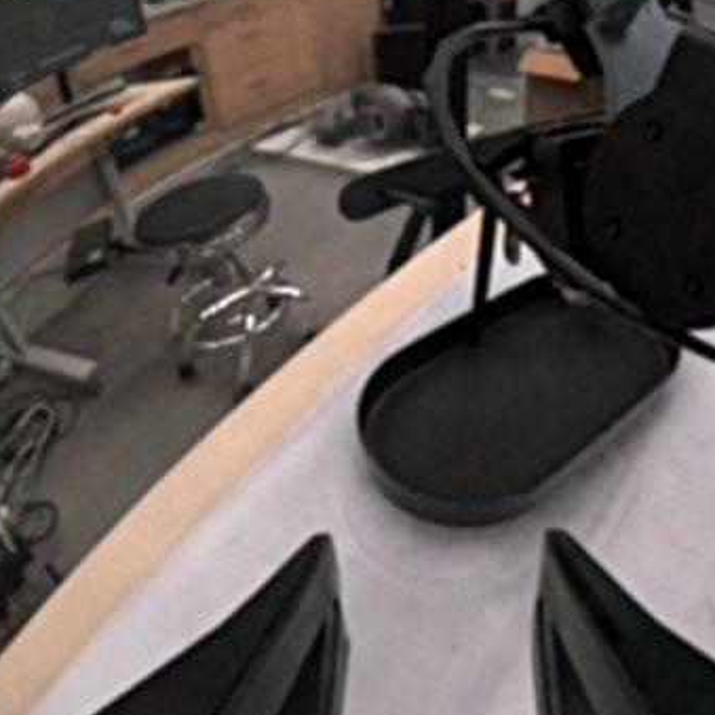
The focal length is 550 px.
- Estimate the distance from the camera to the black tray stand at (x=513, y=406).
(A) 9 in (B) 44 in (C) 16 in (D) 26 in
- C
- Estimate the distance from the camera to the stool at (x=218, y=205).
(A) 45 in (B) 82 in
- A
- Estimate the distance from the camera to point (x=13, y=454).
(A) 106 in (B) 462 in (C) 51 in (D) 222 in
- C
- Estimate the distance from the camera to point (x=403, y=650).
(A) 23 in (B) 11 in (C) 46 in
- B
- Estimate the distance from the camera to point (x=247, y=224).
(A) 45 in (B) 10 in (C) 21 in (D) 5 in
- A
